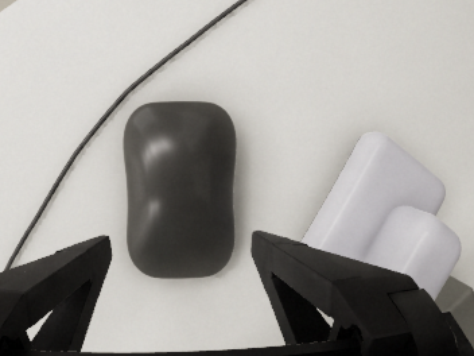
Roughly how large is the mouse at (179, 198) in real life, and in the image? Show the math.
Physical size ≈ 10.2 cm
Opposite edges: (179, 101), (179, 278)
Size in pixels = 278 - 101 = 177 px
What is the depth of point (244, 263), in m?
0.247
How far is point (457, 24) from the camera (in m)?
0.211
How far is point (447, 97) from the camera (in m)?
0.224
